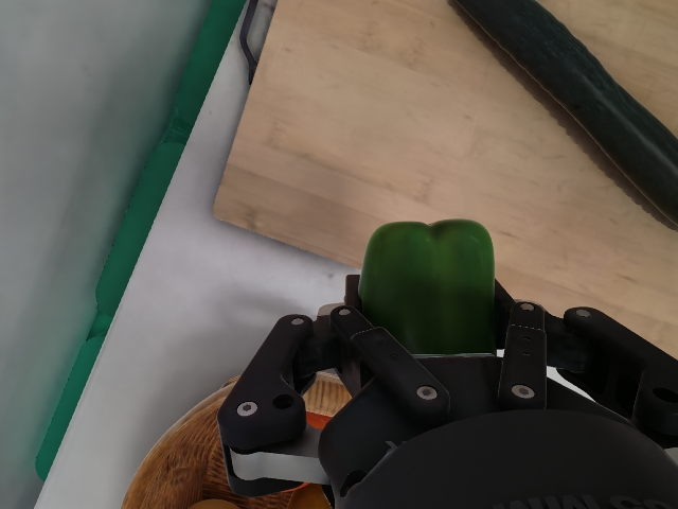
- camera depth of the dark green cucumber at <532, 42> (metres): 0.281
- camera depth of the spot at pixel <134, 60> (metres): 0.450
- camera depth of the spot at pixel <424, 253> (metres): 0.164
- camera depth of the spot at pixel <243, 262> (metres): 0.360
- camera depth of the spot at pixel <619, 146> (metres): 0.291
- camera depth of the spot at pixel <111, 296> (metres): 0.576
